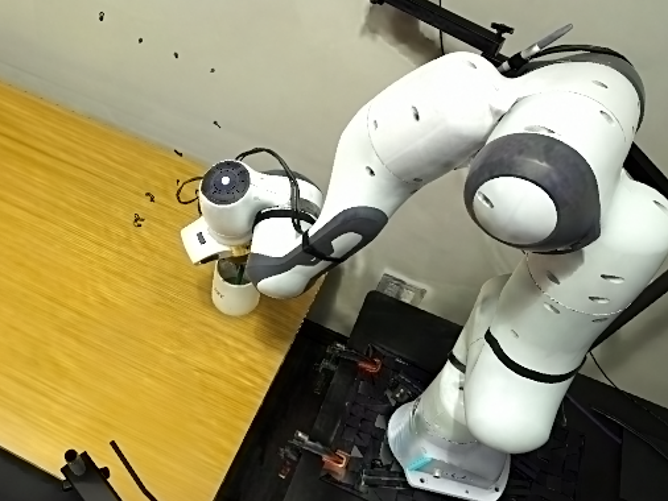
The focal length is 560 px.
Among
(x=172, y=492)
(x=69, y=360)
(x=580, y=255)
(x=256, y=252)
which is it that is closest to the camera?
(x=580, y=255)

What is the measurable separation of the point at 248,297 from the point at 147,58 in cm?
69.7

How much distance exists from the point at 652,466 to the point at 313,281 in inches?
32.48

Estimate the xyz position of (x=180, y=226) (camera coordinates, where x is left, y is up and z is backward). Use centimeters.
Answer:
(34.3, 5.4, -122.0)

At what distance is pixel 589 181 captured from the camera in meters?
0.467

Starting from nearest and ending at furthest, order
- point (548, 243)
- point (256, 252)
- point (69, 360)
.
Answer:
point (548, 243)
point (256, 252)
point (69, 360)

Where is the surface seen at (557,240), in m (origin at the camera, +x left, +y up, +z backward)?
(-0.182, 0.007, -0.489)

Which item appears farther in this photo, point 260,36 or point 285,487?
point 285,487

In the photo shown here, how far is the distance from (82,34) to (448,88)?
1186mm

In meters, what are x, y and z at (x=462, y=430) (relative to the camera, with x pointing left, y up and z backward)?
(-0.189, -0.270, -0.844)

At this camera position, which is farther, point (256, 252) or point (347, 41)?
point (347, 41)

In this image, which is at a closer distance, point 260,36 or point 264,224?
point 264,224

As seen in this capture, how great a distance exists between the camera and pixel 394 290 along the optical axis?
1.656 metres

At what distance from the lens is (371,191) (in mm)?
623

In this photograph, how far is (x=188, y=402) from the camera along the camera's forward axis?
983mm

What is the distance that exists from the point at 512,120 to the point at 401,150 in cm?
10.8

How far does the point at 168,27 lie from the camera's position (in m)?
1.278

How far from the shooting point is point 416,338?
121.0cm

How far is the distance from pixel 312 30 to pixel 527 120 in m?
0.786

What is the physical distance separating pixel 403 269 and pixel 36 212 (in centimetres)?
95.0

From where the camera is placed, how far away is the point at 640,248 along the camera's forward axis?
0.523 meters

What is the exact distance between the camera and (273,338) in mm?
1099

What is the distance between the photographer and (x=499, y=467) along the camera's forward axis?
95.1 cm
